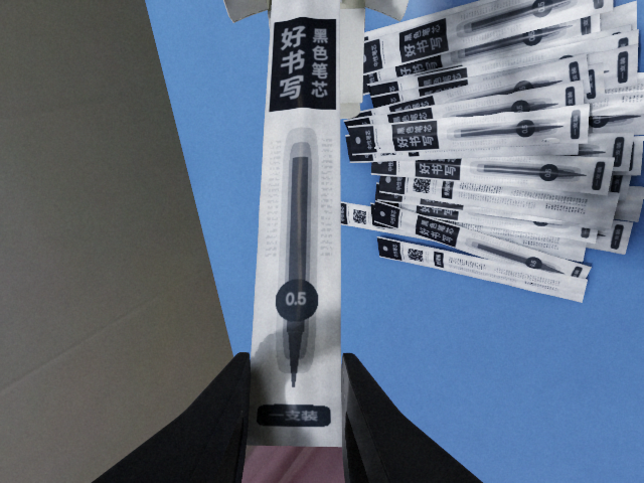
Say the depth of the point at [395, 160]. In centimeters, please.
It's 36.6 centimeters away.
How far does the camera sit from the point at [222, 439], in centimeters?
I'd say 8.1 centimeters.
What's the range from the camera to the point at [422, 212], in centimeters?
Its depth is about 38.0 centimeters.
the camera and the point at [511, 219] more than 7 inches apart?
yep
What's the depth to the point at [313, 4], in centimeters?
Maybe 15.4 centimeters.
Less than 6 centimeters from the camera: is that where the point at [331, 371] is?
nope
